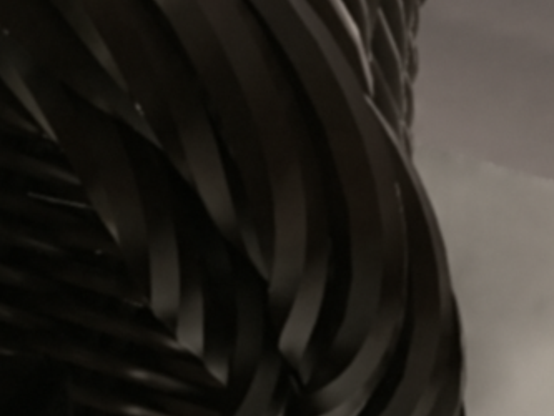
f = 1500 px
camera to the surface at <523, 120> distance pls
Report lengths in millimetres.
551 millimetres
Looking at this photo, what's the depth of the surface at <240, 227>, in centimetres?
6.6 centimetres
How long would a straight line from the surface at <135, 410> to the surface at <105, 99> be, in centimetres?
16.6 centimetres
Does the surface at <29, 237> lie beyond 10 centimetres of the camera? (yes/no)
Yes
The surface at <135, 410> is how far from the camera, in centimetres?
22.3 centimetres
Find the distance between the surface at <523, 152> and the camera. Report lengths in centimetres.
62.0 centimetres
